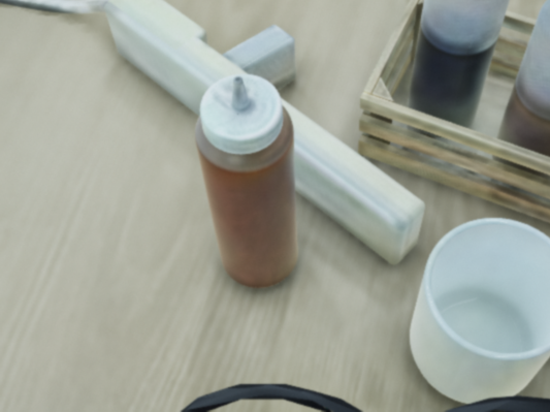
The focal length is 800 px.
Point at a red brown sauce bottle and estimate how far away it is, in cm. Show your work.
Location: (246, 241)
Edge pixels: (209, 204), (295, 193)
Apparent size = sqrt((295 - 209)**2 + (204 - 193)**2) = 87 px
Actual size ~ 4.6 cm
Depth = focal length * actual size / apparent size = 800 * 4.6 / 87 = 42.3 cm
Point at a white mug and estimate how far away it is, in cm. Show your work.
Location: (498, 280)
Edge pixels: (425, 378), (549, 238)
Apparent size = sqrt((549 - 425)**2 + (378 - 238)**2) = 187 px
Actual size ~ 10.5 cm
Depth = focal length * actual size / apparent size = 800 * 10.5 / 187 = 44.9 cm
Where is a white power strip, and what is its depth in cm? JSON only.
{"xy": [364, 211], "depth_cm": 47.7}
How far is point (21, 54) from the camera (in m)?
0.58
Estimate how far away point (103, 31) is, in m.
0.60
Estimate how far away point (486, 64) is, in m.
0.49
